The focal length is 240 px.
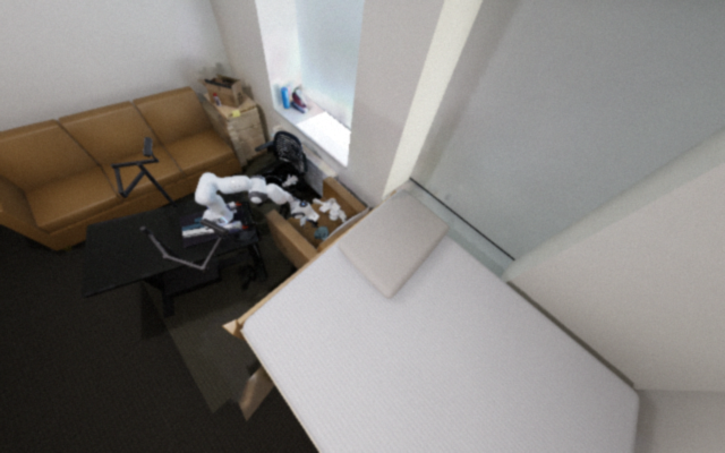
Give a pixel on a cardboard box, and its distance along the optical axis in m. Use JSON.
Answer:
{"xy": [232, 88], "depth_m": 2.641}

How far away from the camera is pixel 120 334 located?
2049 mm

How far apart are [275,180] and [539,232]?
8.086 ft

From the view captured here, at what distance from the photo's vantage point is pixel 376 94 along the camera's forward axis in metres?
1.67

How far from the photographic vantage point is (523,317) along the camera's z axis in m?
1.37

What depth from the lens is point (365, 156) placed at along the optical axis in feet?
6.99

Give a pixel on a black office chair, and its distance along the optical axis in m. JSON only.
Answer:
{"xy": [275, 150], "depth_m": 2.615}

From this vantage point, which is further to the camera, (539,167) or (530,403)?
(539,167)

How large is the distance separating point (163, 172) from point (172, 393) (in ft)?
6.88

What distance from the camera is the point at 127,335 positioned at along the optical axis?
205.1 cm

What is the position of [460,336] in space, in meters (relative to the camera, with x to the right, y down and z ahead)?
(0.525, 0.592, 1.268)

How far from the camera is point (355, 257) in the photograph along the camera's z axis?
1.36 metres

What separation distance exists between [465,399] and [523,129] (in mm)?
1560

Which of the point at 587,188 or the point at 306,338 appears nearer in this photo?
the point at 306,338

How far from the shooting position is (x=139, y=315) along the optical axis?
2.15 metres

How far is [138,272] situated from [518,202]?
2.75m

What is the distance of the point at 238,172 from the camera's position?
319.5 cm

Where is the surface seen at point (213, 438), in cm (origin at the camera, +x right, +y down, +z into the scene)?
(-111.7, 159.2, 177.4)

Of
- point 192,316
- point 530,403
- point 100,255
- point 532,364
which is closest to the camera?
point 530,403

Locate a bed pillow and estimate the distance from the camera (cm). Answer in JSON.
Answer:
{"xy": [390, 250], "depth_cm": 139.5}
